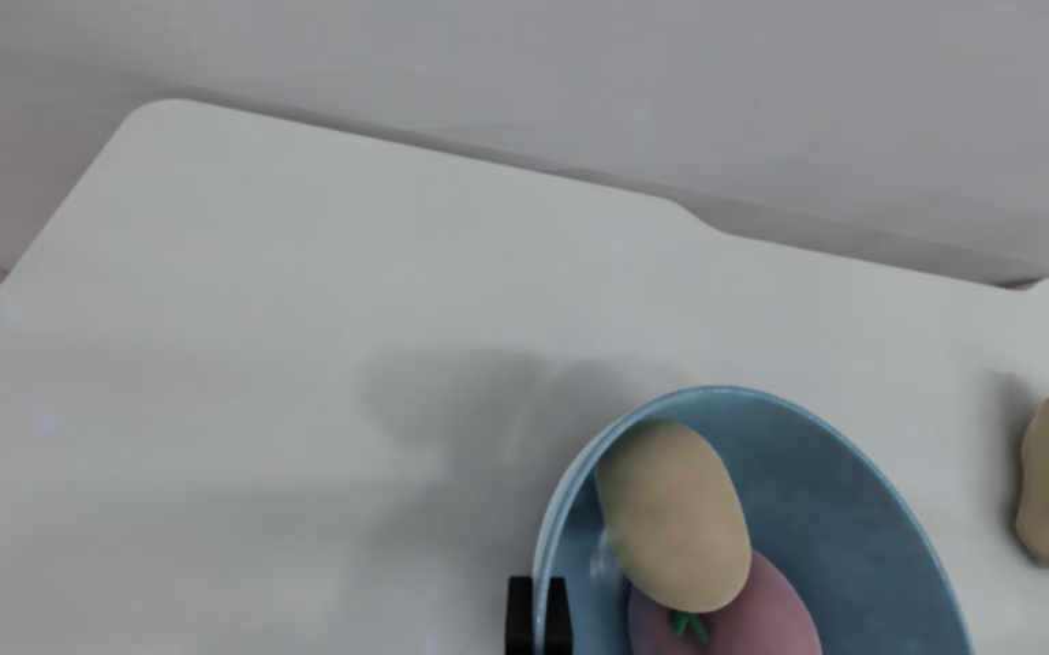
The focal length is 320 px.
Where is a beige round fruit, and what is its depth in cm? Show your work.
Location: (695, 505)
Opposite edges: (607, 532), (738, 499)
Size in pixels = sqrt((738 - 607)**2 + (532 - 499)**2) = 135 px
True size ~ 4.5 cm
Depth = focal length * true size / size in pixels = 320 * 4.5 / 135 = 10.7 cm
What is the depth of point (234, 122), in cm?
23.0
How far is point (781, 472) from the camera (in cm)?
15.1
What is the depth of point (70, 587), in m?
0.139
